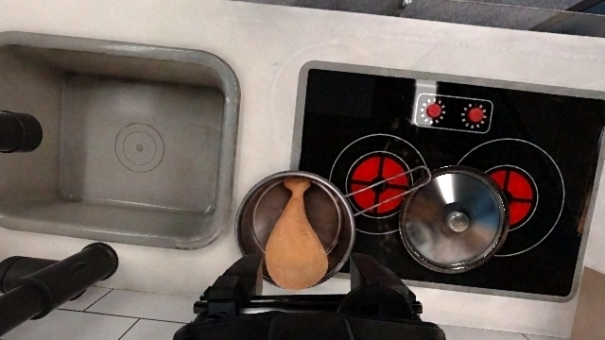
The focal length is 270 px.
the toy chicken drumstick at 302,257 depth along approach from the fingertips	0.033 meters
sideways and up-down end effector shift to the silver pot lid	right 0.136 meters; up 0.023 meters
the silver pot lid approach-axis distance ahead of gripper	0.068 meters
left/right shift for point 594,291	right 0.260 meters
